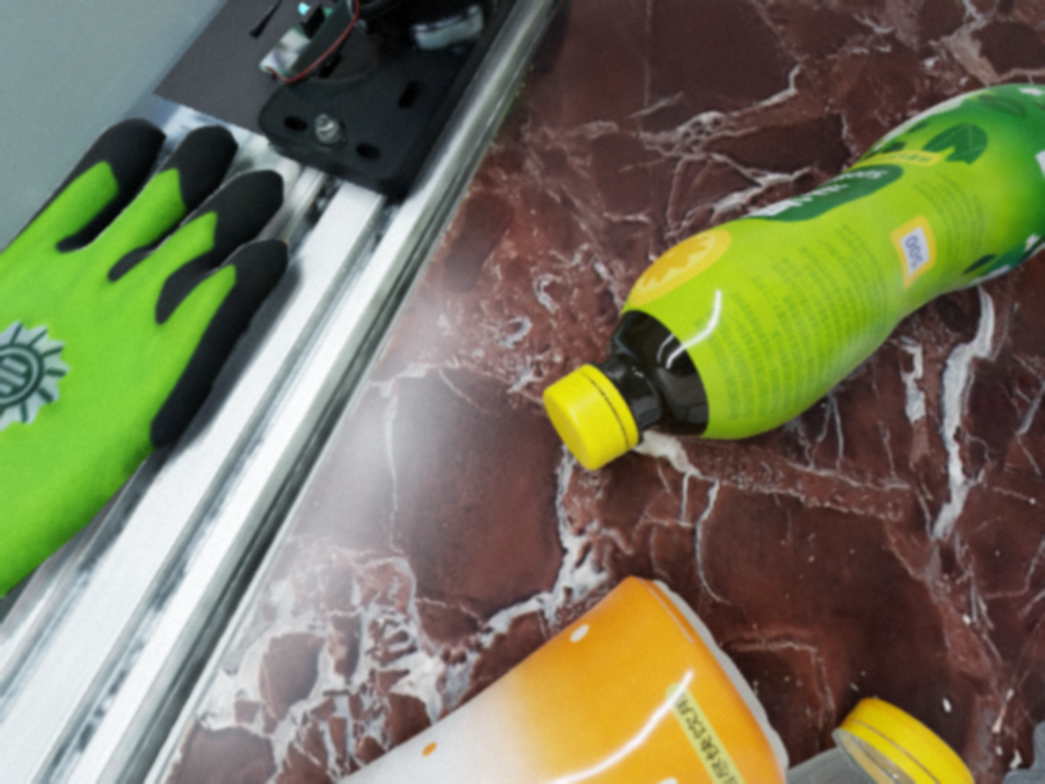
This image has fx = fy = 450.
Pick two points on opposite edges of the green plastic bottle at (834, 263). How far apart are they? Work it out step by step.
Actual span ≈ 5.3 cm
Endpoints: (798, 196), (878, 345)
Apparent span = √((878 − 798)² + (345 − 196)²) = 169 px
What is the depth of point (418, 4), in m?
0.192
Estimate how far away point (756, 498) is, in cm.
17.5
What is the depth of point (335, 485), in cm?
17.3
